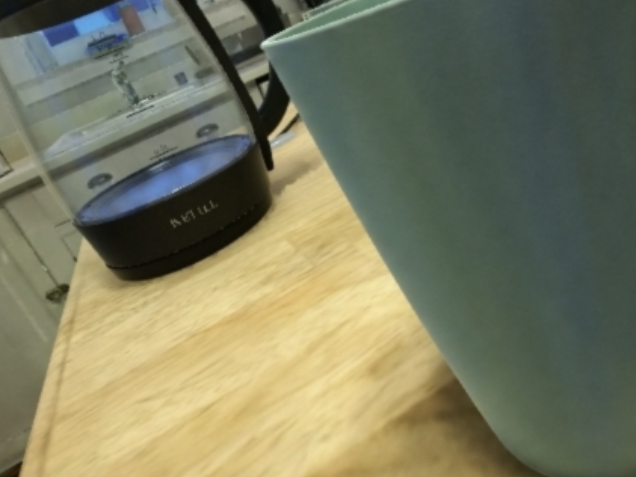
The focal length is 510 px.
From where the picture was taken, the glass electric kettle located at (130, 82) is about 0.314 m away.
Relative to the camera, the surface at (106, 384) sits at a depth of 0.275 m.
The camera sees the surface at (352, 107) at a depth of 0.086 m.
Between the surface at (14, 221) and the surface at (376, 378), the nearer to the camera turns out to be the surface at (376, 378).
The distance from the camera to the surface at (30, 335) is 1.645 m.
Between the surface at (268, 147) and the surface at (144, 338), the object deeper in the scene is the surface at (268, 147).
